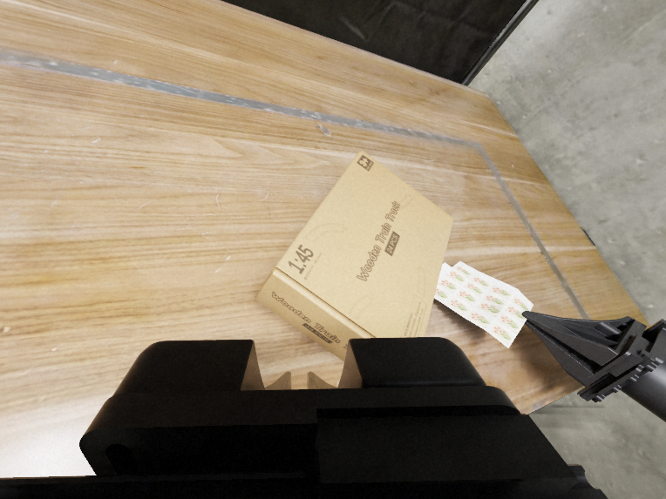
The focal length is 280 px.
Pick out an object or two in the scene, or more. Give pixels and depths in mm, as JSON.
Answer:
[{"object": "brown cardboard box", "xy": [354, 279], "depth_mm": 244}]

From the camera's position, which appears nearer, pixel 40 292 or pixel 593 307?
pixel 40 292

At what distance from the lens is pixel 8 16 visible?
0.27 metres

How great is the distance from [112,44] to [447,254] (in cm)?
53.5

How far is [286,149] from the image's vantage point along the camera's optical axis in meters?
0.38

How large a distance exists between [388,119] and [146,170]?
1.454 feet

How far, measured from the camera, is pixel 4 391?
6.00 inches

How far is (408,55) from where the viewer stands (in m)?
0.74

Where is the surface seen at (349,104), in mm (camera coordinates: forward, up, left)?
(518, 263, -23)

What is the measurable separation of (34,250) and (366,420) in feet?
0.95

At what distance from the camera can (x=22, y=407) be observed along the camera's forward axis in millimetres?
153

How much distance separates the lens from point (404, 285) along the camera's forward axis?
0.878 ft

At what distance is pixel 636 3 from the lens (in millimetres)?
665

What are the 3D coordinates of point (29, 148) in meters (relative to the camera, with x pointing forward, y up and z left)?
(0.223, 0.093, 0.282)

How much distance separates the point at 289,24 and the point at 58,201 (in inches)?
21.63

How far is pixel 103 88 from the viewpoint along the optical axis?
0.29m

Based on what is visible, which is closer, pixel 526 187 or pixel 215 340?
pixel 215 340

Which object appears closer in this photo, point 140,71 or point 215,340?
point 215,340
